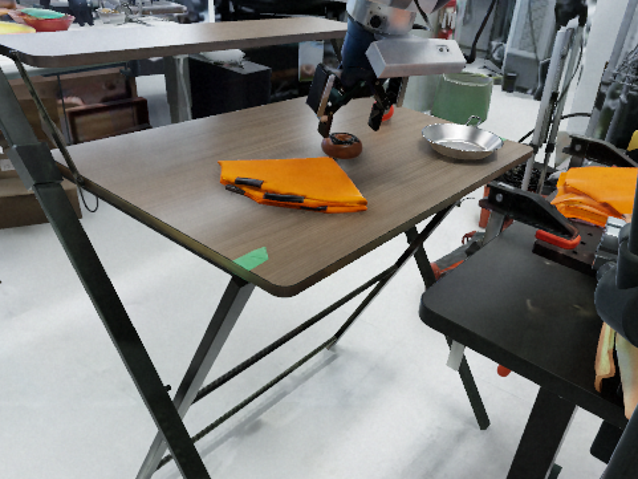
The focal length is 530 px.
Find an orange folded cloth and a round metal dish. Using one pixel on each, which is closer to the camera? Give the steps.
Orange folded cloth: pixel (268, 189), depth ≈ 65.3 cm
Round metal dish: pixel (456, 138), depth ≈ 93.6 cm
Compare the depths: 65.3 < 93.6
Closer: orange folded cloth
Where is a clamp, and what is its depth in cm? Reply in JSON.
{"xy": [539, 208], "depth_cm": 52.2}
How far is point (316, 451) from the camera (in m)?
1.205
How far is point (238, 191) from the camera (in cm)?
66.0
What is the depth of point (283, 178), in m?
0.684
